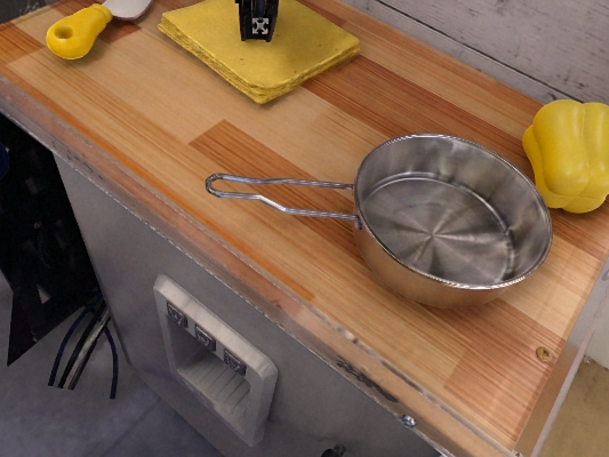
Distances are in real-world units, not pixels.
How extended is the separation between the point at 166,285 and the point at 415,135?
0.211 meters

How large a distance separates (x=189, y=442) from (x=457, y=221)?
560 millimetres

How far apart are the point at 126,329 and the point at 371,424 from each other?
365mm

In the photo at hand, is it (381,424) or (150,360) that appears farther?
(150,360)

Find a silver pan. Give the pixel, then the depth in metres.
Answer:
[409,209], 0.294 metres

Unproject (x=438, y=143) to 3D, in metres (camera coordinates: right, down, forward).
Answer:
(0.075, -0.048, 0.294)

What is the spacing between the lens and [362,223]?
0.810 ft

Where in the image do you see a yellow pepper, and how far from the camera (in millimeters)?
[557,134], 297 millimeters

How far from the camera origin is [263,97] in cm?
32.9

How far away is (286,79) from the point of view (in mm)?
341

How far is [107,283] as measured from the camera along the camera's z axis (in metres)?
0.512

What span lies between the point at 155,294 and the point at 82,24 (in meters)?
0.196

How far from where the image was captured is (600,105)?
0.298 meters

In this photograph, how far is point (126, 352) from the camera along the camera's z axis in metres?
0.667

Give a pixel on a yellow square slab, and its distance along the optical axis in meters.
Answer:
[201,27], 0.362 meters

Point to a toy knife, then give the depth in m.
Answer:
(85, 23), 0.334 m

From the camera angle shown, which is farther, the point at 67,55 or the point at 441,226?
the point at 67,55

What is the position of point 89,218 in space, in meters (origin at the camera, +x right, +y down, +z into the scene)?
(-0.178, -0.008, 0.421)

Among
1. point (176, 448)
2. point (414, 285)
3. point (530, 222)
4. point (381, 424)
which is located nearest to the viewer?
point (414, 285)

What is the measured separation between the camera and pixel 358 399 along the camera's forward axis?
30.6cm

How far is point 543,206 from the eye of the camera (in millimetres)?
268
